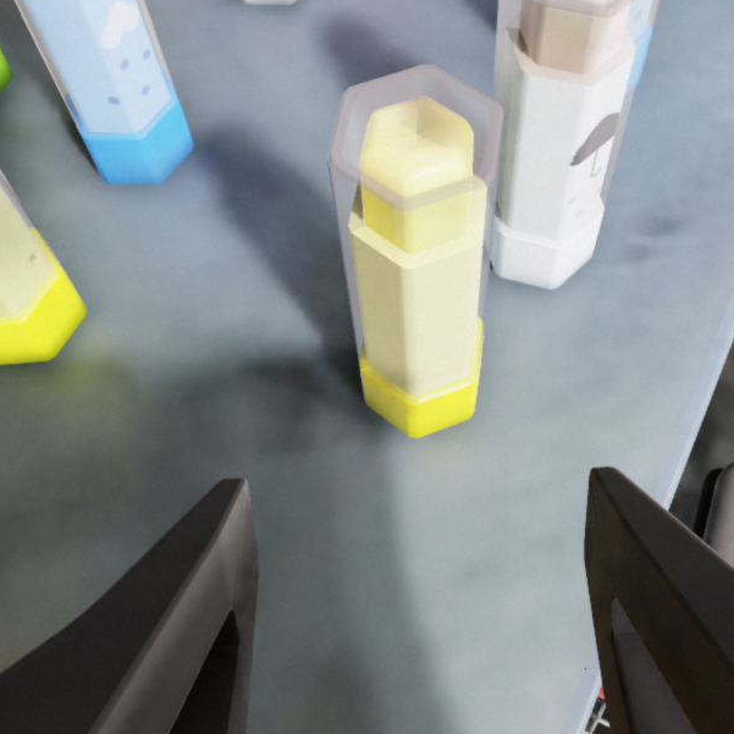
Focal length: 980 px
how far away is the point at [164, 578] from the camera in this shot
Somewhere near 3.5 inches.
What distance is the point at [51, 298] from the camera at?
It's 7.3 inches away.
how far the point at [558, 285] from the point at [662, 646]
The distance is about 4.6 inches.
